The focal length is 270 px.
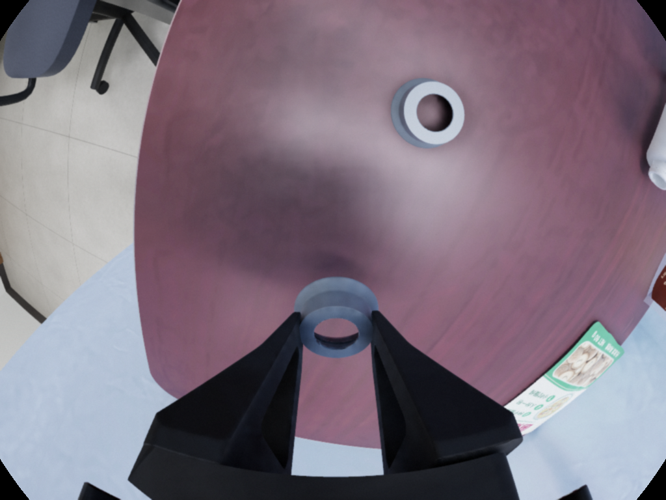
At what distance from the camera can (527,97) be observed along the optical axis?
0.11 m

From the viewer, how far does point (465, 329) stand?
191 mm

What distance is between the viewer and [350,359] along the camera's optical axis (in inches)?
8.12

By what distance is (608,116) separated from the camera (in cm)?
10.5

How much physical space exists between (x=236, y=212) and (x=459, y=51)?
0.512ft

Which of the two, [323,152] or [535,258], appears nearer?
[323,152]

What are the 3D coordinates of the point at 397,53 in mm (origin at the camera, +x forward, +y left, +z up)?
(109, -32, 99)

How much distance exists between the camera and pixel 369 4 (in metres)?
0.10

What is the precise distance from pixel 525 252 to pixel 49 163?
180.9 cm

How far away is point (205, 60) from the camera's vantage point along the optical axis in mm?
110

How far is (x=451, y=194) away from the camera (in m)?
0.14

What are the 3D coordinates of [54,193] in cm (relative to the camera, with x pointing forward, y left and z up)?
(88.2, 150.4, 30.4)

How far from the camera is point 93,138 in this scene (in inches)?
30.54

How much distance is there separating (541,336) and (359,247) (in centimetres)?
20.9

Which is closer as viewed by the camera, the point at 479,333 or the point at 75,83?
the point at 479,333

